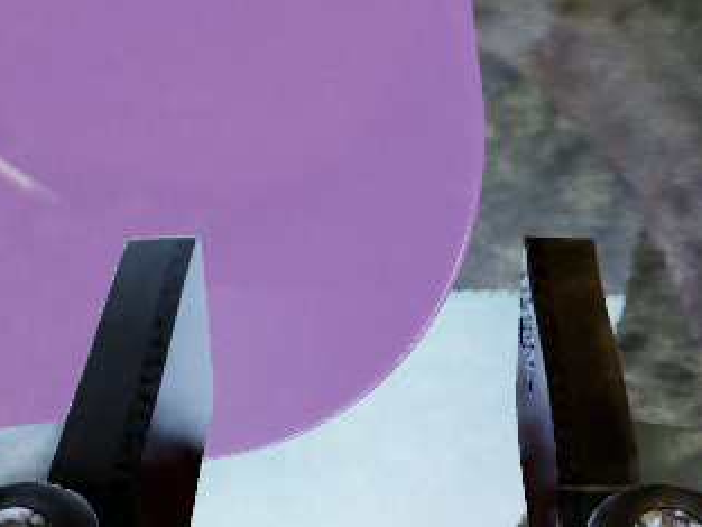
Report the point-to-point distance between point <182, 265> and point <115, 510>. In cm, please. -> About 3.0 cm
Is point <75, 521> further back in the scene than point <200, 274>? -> No
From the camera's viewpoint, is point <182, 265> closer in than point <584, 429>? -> No
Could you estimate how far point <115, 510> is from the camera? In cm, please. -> About 10.9 cm
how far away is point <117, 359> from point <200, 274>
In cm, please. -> About 2.0 cm
